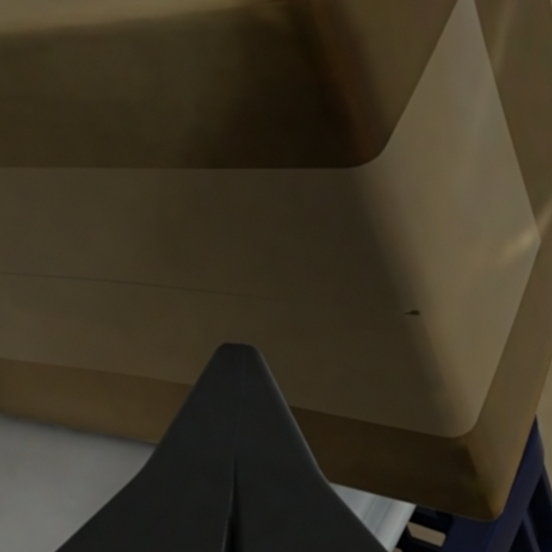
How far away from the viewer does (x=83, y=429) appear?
6.84 inches

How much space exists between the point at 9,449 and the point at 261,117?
0.355 ft

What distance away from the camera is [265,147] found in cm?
9.9

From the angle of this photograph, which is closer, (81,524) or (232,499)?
(232,499)

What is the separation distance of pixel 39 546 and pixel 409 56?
10.5 centimetres

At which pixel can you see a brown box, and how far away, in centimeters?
(195, 44), 9.2 centimeters

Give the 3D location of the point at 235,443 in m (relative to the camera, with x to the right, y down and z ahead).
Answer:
(-0.004, 0.015, 0.086)

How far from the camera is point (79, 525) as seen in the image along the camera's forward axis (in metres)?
0.16

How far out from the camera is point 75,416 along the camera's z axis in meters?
0.17

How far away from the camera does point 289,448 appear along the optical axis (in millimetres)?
85

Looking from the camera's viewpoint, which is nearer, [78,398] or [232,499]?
[232,499]

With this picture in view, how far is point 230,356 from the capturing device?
0.350 ft

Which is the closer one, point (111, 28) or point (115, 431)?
point (111, 28)

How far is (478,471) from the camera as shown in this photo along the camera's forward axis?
128 millimetres

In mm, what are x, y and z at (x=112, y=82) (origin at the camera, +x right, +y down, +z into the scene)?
(-18, -21, 101)

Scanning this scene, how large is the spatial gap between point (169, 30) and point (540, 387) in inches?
3.30

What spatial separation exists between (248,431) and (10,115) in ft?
0.17

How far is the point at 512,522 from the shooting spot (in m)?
0.39
